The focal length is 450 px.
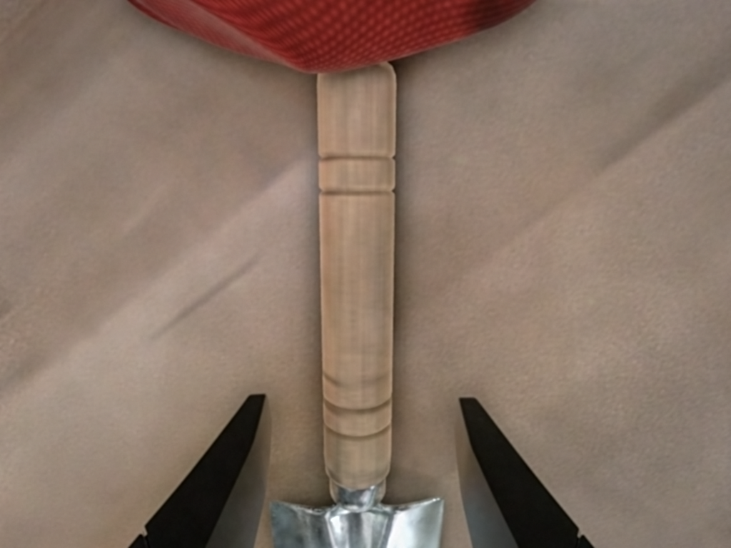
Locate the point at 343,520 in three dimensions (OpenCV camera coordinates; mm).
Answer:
(-6, 65, 119)

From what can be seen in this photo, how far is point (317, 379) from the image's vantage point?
4.70 inches

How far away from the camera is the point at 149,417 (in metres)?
0.122

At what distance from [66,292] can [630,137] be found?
0.143m

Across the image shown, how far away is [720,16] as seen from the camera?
0.328 ft

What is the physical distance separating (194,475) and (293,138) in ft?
0.242

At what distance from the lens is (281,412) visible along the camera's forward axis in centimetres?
12.1

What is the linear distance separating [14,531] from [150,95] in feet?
0.424

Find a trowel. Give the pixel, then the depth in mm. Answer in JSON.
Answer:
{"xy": [367, 440], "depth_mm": 104}

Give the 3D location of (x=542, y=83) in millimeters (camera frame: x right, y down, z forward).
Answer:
(40, -44, 103)

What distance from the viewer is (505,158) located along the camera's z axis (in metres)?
0.107

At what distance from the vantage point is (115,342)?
11.8cm

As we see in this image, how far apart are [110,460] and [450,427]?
9.4cm

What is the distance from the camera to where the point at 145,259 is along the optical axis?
113 millimetres

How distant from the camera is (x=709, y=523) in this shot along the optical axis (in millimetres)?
127
